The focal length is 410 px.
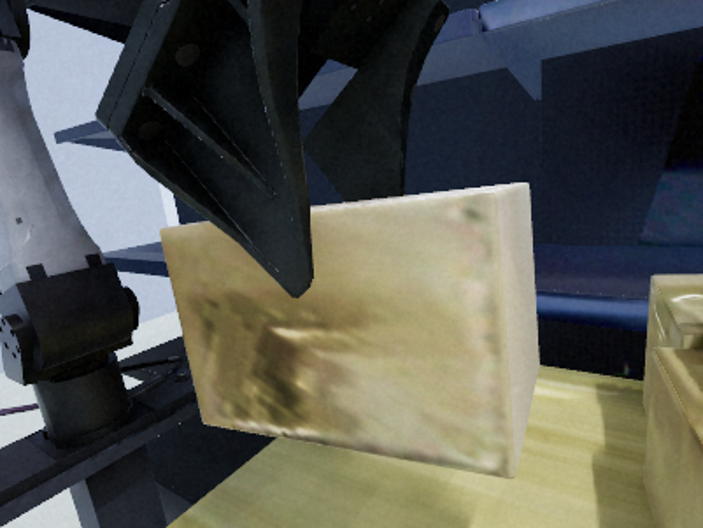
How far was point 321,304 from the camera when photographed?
0.483 feet

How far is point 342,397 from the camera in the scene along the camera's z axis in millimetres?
151

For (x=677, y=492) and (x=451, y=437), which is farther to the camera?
(x=677, y=492)

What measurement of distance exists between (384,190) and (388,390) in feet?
0.360

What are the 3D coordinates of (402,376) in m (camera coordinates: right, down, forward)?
(0.019, 0.038, 0.137)

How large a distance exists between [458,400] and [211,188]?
0.112 meters

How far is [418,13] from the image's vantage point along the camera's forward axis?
0.619ft

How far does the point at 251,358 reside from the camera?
171mm

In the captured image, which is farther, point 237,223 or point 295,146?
point 237,223

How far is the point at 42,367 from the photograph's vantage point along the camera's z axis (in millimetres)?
339

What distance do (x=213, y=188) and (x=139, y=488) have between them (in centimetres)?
39.2

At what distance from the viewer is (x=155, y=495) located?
0.432 meters

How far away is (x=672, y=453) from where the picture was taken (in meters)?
0.193

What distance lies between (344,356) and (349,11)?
138mm

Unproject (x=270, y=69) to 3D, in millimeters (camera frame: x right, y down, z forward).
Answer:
(-21, -54, 120)

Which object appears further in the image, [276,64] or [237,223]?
[237,223]

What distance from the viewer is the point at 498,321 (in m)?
0.116
